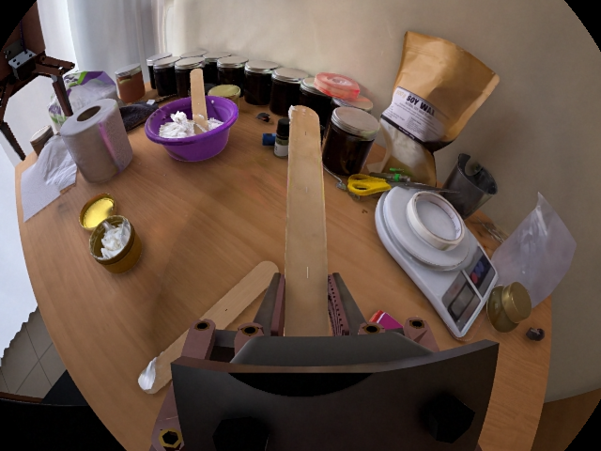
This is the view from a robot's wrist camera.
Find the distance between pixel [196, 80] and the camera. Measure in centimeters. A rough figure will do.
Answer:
~37 centimeters
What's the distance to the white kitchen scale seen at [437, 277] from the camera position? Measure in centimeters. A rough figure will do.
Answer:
~27 centimeters
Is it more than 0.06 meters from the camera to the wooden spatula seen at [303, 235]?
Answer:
yes
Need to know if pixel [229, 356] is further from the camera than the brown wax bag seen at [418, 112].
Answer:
no
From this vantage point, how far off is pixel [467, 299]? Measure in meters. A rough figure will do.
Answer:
~0.26 meters
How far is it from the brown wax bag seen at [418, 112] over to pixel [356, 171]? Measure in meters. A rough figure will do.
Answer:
~0.14 meters
